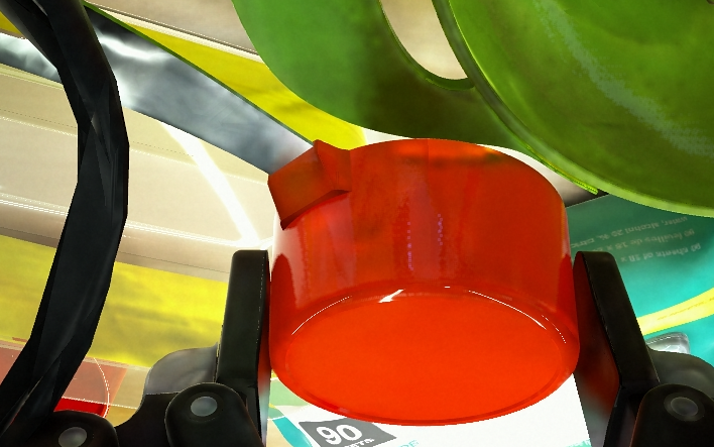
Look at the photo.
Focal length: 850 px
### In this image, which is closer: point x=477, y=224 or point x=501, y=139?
Point x=477, y=224

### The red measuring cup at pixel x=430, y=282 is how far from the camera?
~14.2 cm

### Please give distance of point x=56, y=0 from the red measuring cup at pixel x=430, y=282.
~7.9 cm

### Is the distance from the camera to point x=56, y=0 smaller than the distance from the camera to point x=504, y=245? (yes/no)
Yes

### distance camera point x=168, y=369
~14.2 cm

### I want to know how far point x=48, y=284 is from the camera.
~12.4 cm

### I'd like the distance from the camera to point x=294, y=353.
~16.2 cm

